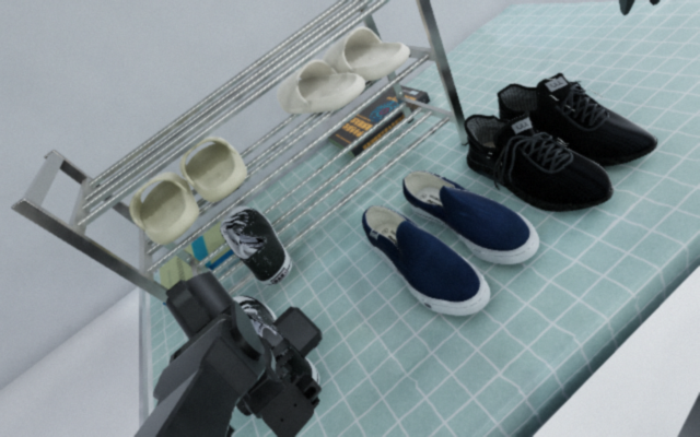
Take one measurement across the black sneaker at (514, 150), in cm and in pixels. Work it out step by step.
Physical size ≈ 25.7 cm
Endpoints: (469, 116), (588, 207)
Apparent size = √((588 − 469)² + (207 − 116)²) = 150 px
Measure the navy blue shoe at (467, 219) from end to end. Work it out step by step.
Physical size ≈ 25.2 cm
Endpoints: (402, 187), (534, 253)
Apparent size = √((534 − 402)² + (253 − 187)²) = 148 px
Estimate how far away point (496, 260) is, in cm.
54.2
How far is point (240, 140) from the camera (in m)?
0.950
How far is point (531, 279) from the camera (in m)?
0.516
